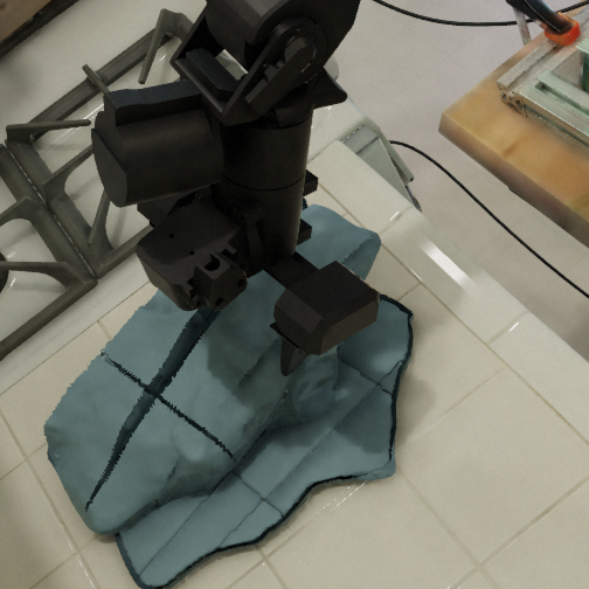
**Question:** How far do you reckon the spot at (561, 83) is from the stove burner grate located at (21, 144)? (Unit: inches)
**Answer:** 21.7 inches

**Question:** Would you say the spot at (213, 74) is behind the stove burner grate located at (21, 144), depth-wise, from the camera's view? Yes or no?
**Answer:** No

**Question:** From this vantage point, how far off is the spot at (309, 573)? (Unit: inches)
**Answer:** 33.4 inches

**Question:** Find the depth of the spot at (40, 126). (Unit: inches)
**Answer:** 48.6 inches

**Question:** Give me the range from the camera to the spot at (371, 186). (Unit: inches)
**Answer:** 41.1 inches

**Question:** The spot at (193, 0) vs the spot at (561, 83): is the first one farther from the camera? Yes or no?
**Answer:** Yes

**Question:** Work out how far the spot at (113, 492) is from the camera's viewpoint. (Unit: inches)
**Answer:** 35.6 inches

